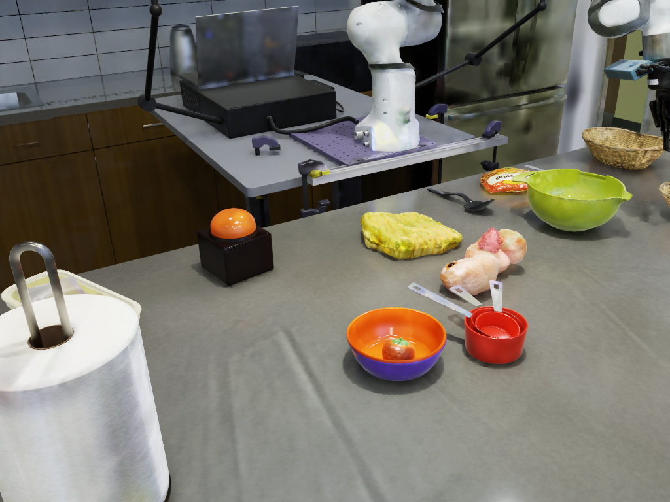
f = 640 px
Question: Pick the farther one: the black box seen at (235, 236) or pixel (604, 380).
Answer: The black box seen at (235, 236).

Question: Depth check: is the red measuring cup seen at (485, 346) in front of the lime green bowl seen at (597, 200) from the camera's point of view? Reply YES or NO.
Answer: YES.

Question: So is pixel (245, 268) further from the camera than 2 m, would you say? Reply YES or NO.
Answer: NO.

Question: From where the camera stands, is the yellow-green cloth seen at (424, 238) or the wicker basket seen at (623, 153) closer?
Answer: The yellow-green cloth.

